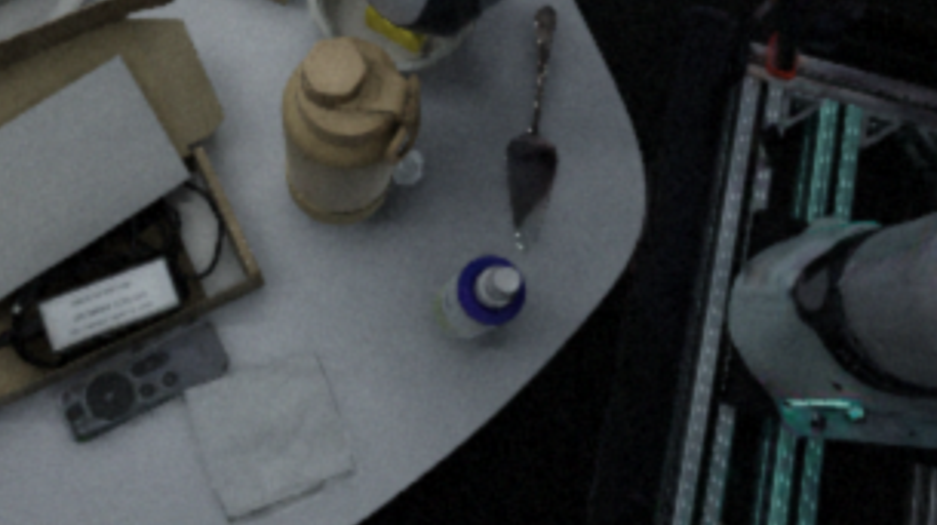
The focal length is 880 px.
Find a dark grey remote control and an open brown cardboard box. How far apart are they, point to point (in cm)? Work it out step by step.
Dark grey remote control: at (93, 397), depth ≈ 72.8 cm
Open brown cardboard box: at (182, 96), depth ≈ 74.5 cm
Difference across the image ≈ 26.0 cm
Depth difference = 74.5 − 72.8 = 1.7 cm
Distance = √(difference across the image² + depth difference²) = √(26.0² + 1.7²) = 26.1 cm
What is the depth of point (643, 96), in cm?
167.6
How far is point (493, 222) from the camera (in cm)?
79.6
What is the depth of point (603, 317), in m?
1.56
